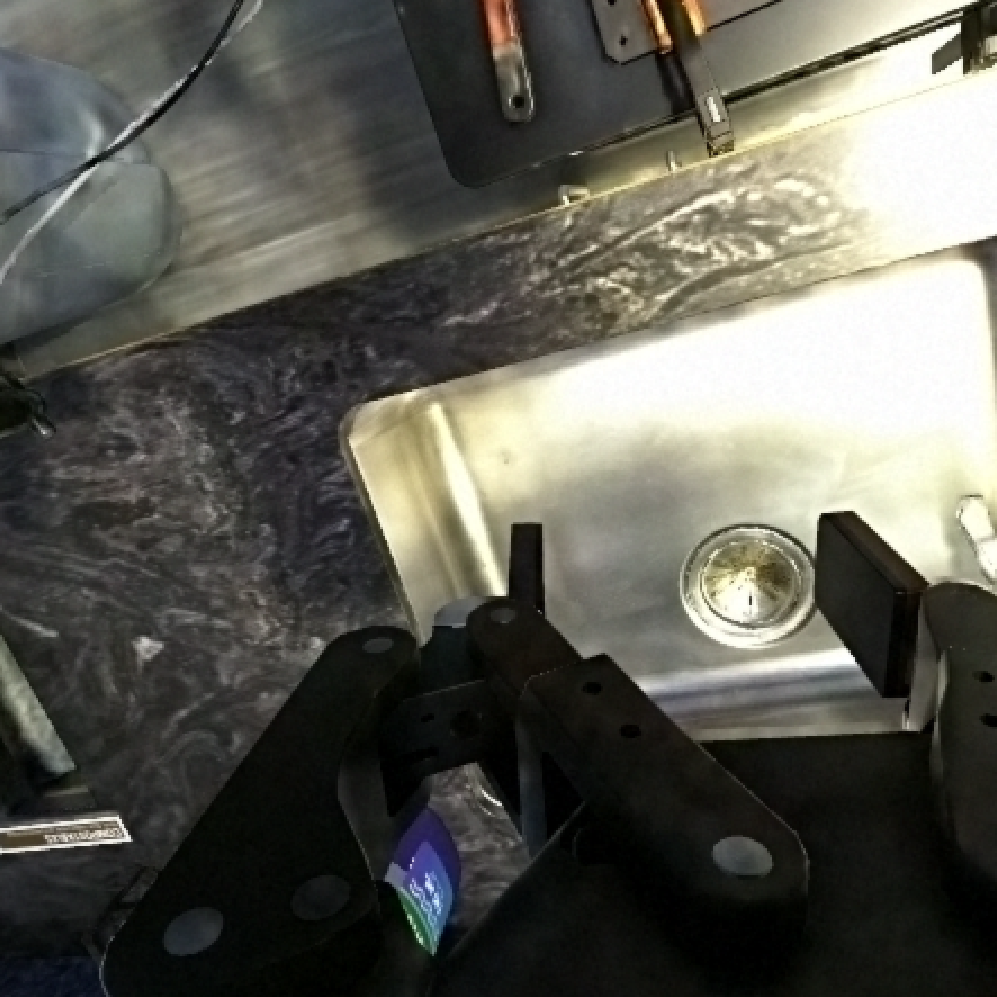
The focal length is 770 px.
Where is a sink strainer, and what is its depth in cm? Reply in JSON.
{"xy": [755, 581], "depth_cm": 74.8}
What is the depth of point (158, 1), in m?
1.33
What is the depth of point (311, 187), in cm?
139.2
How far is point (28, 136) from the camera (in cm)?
115.5
